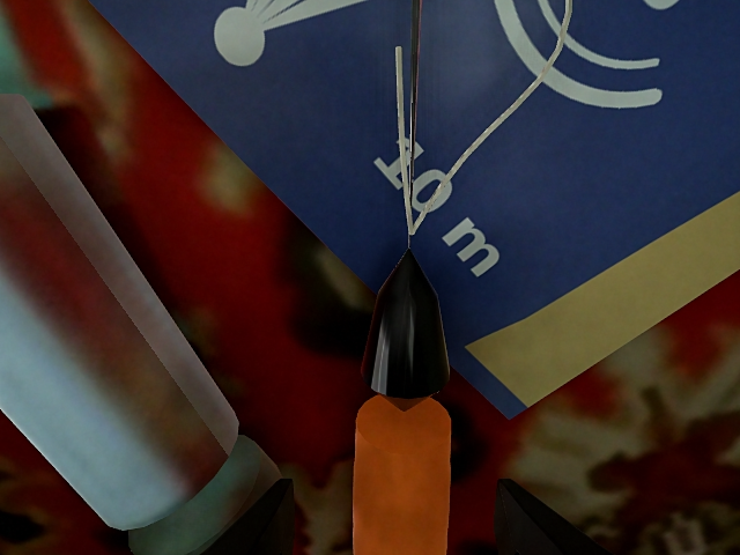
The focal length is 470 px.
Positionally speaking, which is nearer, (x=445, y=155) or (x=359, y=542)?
(x=445, y=155)

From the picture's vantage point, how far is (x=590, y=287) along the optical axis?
104mm

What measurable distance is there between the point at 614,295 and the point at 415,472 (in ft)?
0.194

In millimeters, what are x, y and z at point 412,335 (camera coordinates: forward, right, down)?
(89, 8, 11)

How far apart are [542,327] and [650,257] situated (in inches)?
1.07

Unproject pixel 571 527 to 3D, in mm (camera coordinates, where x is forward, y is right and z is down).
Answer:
(79, 34, 42)

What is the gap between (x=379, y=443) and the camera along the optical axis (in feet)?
0.322

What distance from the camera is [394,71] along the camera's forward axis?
3.39 inches

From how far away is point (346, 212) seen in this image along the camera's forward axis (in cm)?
9.8

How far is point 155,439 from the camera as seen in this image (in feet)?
0.282

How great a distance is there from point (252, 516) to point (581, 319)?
81mm

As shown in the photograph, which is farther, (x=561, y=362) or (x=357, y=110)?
(x=561, y=362)

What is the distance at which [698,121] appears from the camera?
9.0 cm

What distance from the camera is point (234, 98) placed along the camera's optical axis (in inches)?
3.50

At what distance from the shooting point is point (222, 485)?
10.2 cm

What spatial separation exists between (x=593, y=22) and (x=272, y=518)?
0.104 meters
